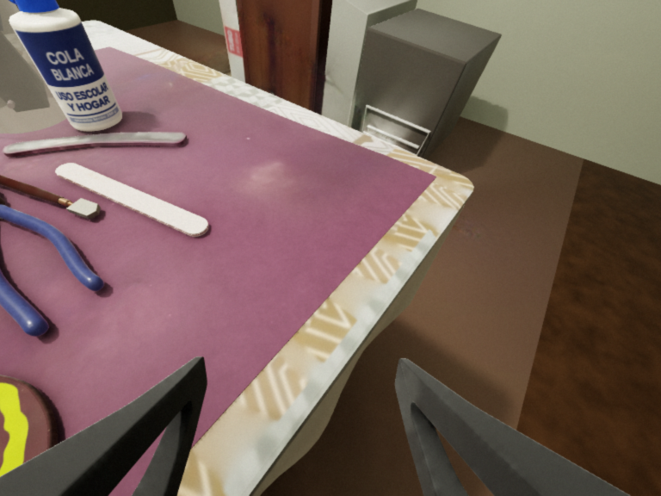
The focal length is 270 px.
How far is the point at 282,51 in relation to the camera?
1449 millimetres

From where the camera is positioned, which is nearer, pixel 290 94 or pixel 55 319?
pixel 55 319

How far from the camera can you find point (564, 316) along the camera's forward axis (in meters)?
1.134

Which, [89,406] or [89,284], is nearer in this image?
[89,406]

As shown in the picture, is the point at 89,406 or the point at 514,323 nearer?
the point at 89,406

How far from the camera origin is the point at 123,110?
0.327 metres

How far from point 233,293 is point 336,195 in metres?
0.139

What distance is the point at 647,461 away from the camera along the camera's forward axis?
86.8 cm

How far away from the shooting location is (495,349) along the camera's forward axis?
3.314ft

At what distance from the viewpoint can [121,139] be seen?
279 millimetres

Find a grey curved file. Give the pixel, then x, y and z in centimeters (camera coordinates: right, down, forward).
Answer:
(98, 139), at (-25.9, -12.1, 27.6)

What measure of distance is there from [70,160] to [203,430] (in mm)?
302

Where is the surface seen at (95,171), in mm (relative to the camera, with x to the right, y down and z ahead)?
(-239, -77, 252)

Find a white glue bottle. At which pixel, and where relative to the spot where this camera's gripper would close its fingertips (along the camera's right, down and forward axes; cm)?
[59, 46], offset (-24.5, -23.8, 12.5)

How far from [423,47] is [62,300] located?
51.69 inches

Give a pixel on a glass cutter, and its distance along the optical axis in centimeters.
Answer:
(84, 207), 21.2 centimeters

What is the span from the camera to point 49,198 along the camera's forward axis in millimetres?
213

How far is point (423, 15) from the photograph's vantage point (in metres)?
1.336

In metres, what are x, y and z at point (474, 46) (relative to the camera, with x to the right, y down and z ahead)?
(0.558, -0.806, 1.167)

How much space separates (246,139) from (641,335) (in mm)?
1524

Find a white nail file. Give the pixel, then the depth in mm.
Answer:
[146,207], 224 mm
